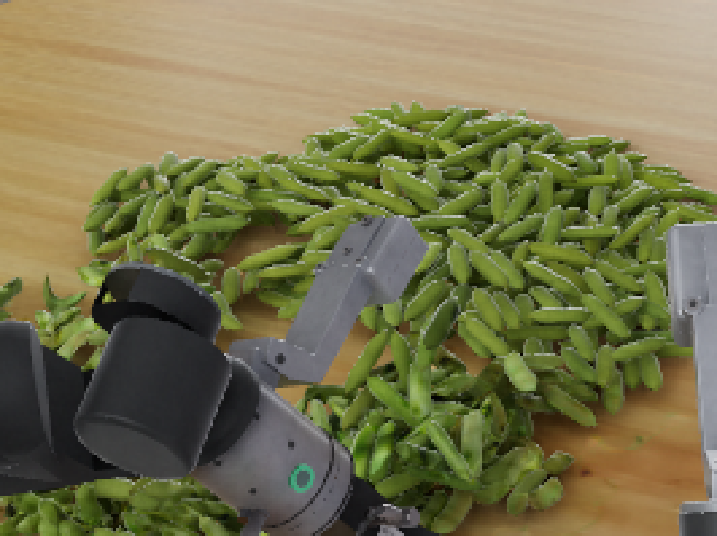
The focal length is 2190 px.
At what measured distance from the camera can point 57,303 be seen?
1503 mm

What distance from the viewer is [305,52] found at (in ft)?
6.174

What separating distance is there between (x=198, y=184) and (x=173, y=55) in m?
0.292

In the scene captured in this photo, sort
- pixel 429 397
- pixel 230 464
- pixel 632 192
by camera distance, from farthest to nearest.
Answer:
pixel 632 192 > pixel 429 397 > pixel 230 464

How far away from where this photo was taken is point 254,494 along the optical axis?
1.043 metres

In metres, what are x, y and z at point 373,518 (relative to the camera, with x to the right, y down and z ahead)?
(0.007, 0.120, 1.058)

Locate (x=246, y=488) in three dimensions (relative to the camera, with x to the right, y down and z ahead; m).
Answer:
(-0.053, 0.105, 1.041)

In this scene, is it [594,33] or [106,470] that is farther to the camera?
[594,33]

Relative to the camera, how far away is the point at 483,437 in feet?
4.240

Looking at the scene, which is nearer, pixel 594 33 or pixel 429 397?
pixel 429 397

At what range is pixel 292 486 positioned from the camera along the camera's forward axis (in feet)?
3.427

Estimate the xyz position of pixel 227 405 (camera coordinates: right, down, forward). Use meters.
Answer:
(-0.061, 0.064, 1.021)

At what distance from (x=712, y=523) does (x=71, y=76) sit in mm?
1244

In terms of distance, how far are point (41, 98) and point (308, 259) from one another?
42.4 cm

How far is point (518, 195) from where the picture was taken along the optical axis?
1.550m

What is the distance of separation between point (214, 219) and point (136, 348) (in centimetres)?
58.1

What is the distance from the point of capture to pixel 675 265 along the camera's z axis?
84.1cm

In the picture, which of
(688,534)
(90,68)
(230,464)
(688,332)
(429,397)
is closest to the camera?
(688,534)

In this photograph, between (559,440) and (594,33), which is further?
(594,33)

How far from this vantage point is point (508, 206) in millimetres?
1549

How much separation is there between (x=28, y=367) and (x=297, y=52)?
0.931m

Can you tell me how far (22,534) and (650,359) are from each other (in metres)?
0.416

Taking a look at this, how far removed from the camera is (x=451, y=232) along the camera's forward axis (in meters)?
1.524
